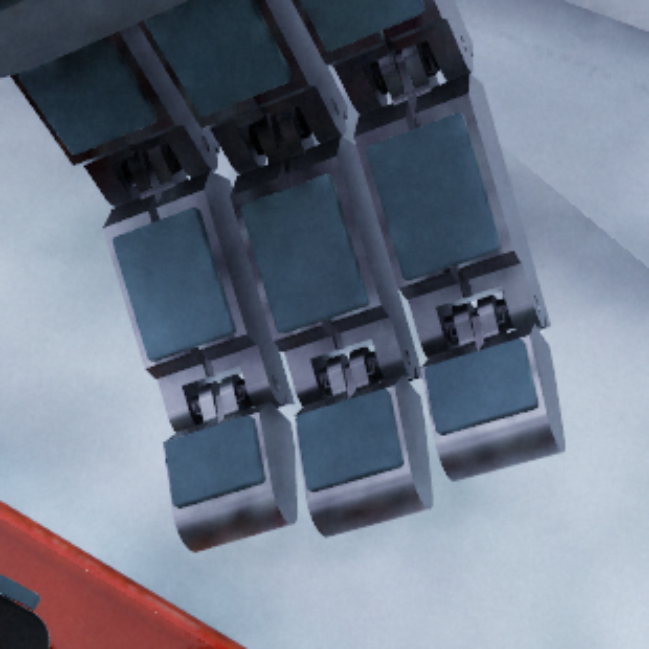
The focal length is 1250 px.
<question>What's the camera's distance to the spot at (x=522, y=417)?</question>
<answer>256 mm</answer>
<question>How far back from the lens is the spot at (x=566, y=264)?</question>
<answer>513 mm</answer>
<question>The spot at (x=478, y=65) is how far from the camera?</question>
<answer>646 mm</answer>
<question>Which is at less depth: the spot at (x=298, y=465) or the spot at (x=507, y=112)?</question>
<answer>The spot at (x=298, y=465)</answer>
